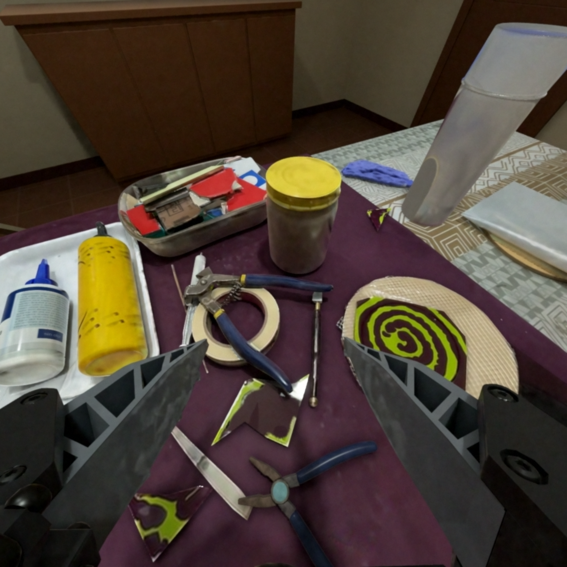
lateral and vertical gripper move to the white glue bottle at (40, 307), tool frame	left: 10.7 inches and down: 0.8 inches
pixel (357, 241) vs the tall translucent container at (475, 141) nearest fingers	pixel (357, 241)
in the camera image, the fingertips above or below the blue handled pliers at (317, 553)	above
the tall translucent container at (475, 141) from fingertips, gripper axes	right: 10.7 inches, up: 7.3 inches and forward: 8.3 inches
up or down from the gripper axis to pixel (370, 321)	down
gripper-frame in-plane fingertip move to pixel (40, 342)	left: 9.8 inches and down: 1.9 inches
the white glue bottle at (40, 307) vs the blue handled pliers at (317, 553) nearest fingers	the blue handled pliers
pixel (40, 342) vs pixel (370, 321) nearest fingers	pixel (370, 321)
